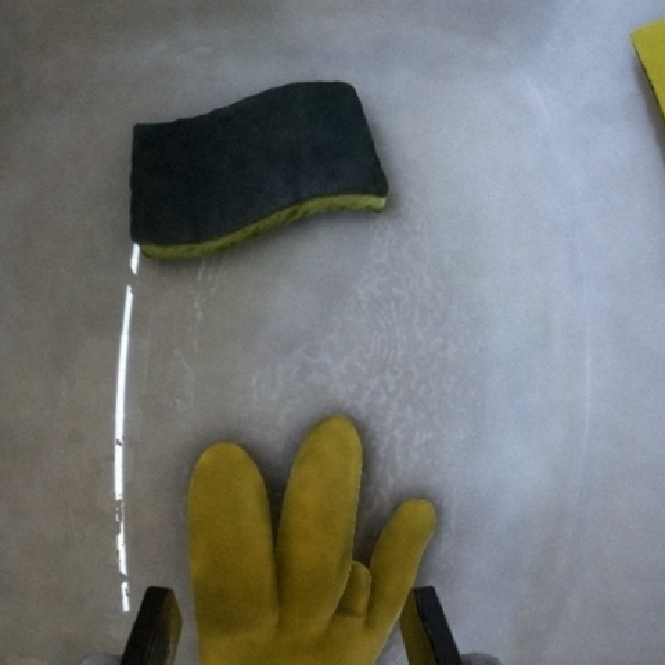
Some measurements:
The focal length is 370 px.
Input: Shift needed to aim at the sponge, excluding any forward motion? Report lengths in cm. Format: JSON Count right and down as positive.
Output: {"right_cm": -0.4, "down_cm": -14.4}
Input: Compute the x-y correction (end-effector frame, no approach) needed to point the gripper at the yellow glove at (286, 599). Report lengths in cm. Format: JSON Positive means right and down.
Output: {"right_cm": -0.1, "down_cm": 2.9}
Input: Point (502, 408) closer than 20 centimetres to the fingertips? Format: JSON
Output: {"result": true}
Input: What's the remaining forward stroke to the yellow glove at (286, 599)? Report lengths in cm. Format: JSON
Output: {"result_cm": 1.7}
